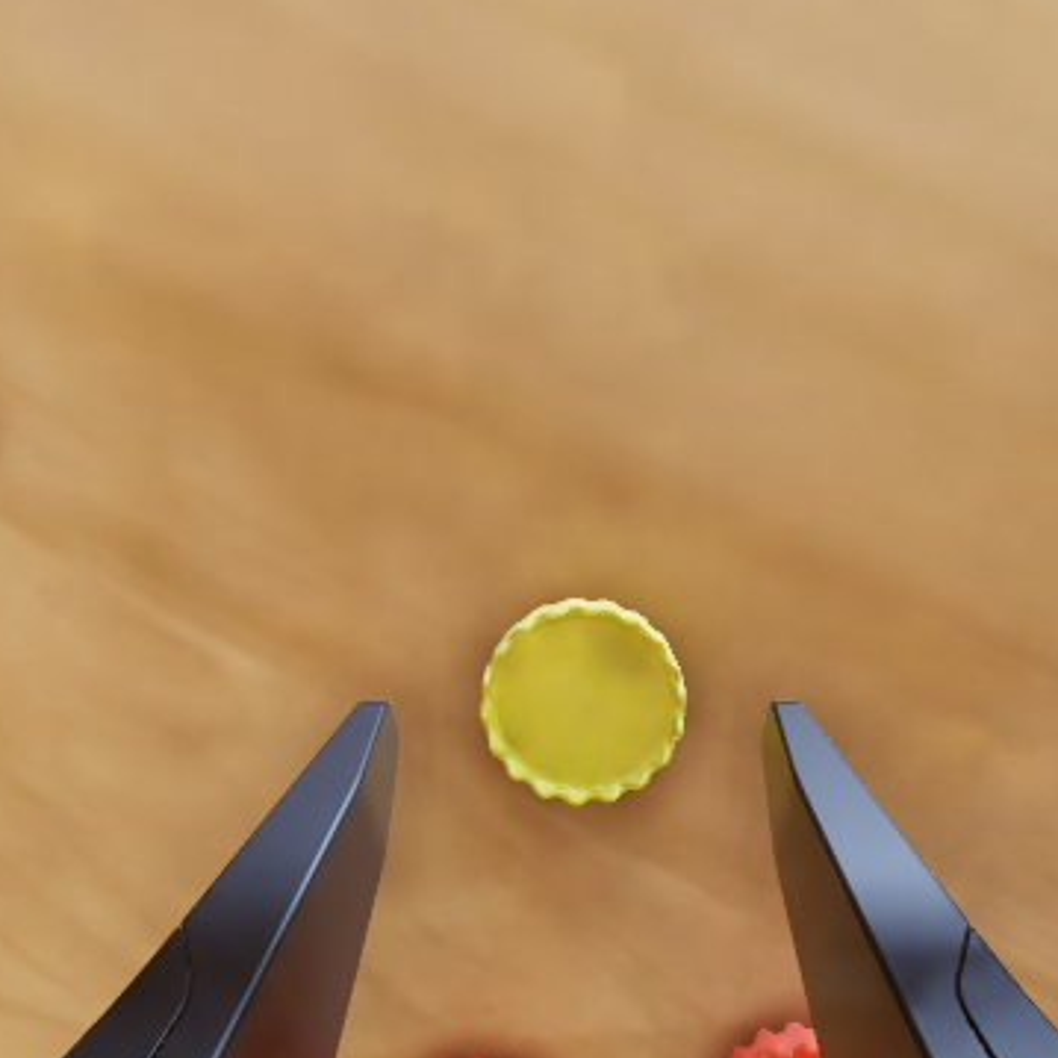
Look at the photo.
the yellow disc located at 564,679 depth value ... 122 millimeters
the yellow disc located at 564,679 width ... 32 millimeters
